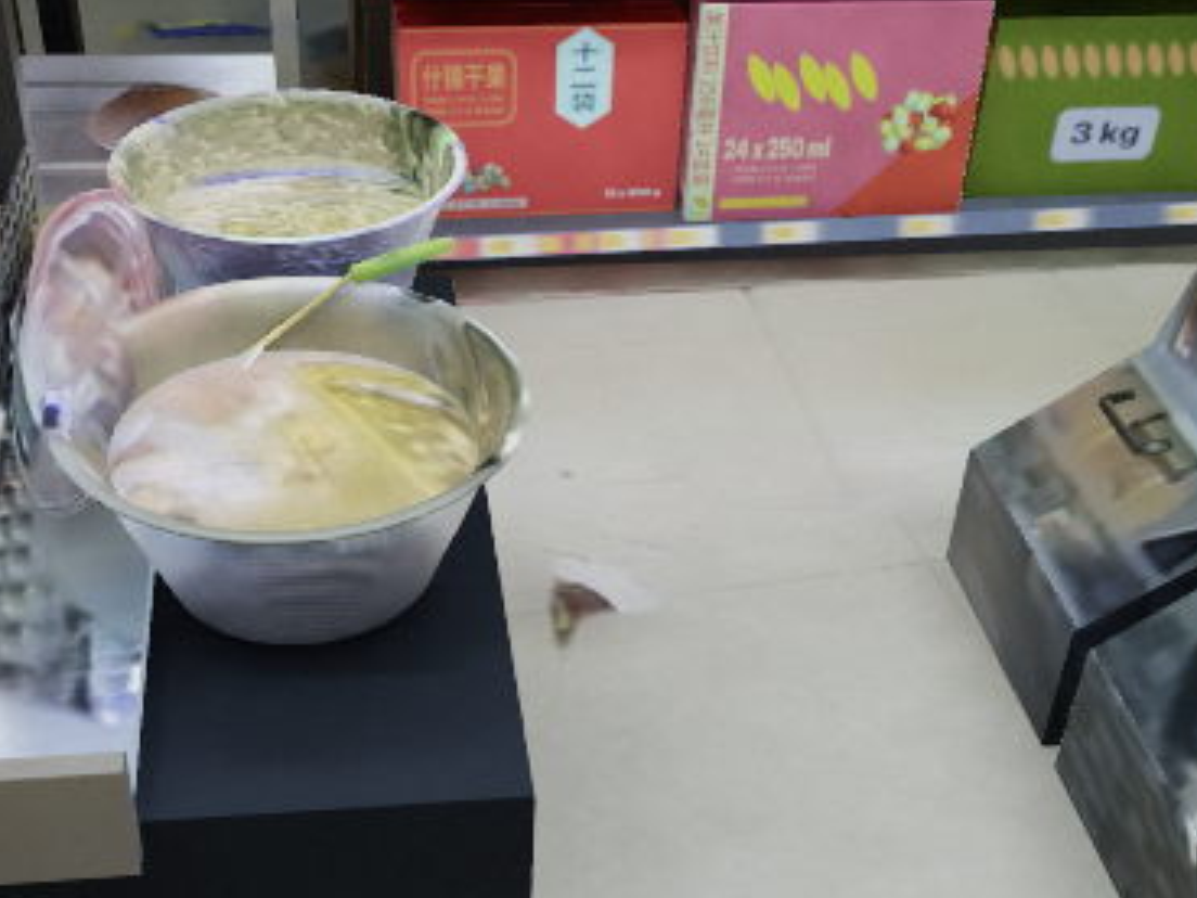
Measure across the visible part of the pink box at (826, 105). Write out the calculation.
True size ≈ 51.6 cm
Endpoints: (686, 105), (975, 105)
Size in the image = 975 - 686 = 289 px
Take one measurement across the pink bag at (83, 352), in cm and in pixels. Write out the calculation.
True size ≈ 8.4 cm
Endpoints: (19, 341), (129, 361)
Size in the image = √((129 - 19)² + (361 - 341)²) = 112 px
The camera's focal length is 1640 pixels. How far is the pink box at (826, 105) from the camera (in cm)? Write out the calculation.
Depth = focal length · true size / size in the image = 1640 · 51.6 / 289 = 292.8 cm
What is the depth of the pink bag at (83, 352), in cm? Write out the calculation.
Depth = focal length · true size / size in the image = 1640 · 8.4 / 112 = 123.0 cm
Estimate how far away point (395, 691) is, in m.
1.210
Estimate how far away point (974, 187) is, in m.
3.034
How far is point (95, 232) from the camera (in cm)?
136.3
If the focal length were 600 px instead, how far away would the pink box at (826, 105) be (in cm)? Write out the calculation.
Depth = focal length · true size / size in the image = 600 · 51.6 / 289 = 107.1 cm
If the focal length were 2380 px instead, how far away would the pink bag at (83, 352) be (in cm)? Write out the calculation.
Depth = focal length · true size / size in the image = 2380 · 8.4 / 112 = 178.5 cm
